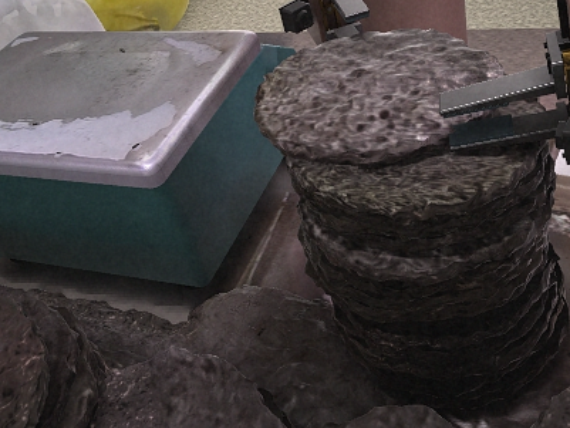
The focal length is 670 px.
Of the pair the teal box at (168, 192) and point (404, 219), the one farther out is the teal box at (168, 192).
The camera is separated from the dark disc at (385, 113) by 49.6 cm.
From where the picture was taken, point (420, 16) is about 94.0 cm away.
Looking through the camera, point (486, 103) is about 42.3 cm away.
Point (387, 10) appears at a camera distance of 94.2 cm.
